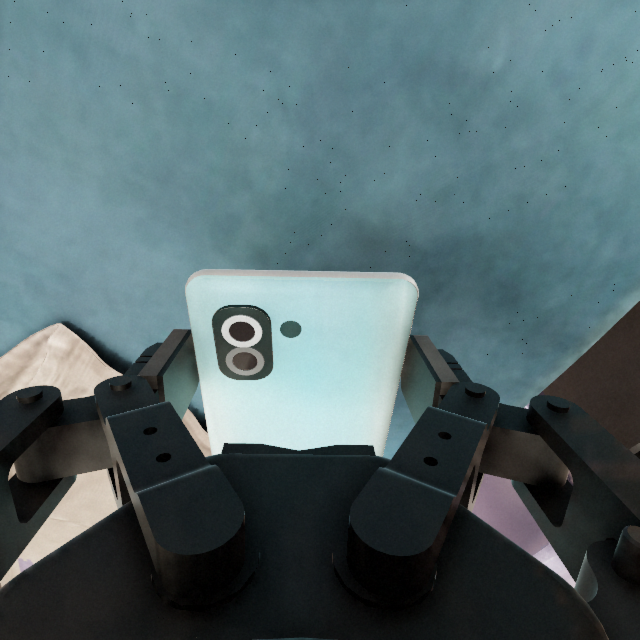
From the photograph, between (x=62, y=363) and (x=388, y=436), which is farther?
(x=388, y=436)

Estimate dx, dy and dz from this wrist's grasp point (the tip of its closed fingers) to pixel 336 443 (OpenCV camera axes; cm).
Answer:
(1.3, 3.7, 1.9)

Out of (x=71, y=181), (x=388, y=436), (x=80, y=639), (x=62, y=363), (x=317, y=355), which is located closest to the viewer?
(x=80, y=639)

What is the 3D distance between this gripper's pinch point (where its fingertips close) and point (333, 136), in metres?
0.109

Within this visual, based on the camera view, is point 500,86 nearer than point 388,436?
Yes

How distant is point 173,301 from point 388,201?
0.135 m

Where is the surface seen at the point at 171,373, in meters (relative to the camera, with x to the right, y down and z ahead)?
(-0.042, 0.015, 0.120)

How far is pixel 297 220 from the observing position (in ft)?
0.731

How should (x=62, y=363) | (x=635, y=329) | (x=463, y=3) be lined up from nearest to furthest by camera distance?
(x=463, y=3)
(x=62, y=363)
(x=635, y=329)

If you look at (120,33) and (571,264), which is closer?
(120,33)

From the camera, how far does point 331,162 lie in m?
0.206

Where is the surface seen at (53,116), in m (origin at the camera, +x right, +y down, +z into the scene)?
(-0.119, -0.091, 0.191)

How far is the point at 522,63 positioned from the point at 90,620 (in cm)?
22.7

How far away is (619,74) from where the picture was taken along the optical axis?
0.186m

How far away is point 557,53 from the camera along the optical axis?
0.181 metres

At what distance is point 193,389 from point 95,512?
0.989 feet

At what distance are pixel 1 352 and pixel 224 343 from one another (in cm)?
21.8

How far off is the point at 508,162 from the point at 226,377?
16.8 cm

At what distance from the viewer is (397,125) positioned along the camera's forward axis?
0.196 meters

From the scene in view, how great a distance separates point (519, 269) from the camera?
24.3 centimetres

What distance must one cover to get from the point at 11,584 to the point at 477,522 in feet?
0.224

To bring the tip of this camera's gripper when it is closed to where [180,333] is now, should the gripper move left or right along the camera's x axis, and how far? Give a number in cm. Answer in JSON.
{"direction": "left", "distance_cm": 3.9}

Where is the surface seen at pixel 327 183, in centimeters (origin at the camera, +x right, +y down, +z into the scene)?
(0.4, -6.8, 21.2)

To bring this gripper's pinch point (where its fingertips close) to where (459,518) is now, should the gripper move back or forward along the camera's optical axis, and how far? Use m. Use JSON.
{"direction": "back", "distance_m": 0.083}

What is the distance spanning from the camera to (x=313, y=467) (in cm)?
8.1

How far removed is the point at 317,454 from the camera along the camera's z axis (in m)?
0.086

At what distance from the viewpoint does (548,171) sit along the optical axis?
0.690ft
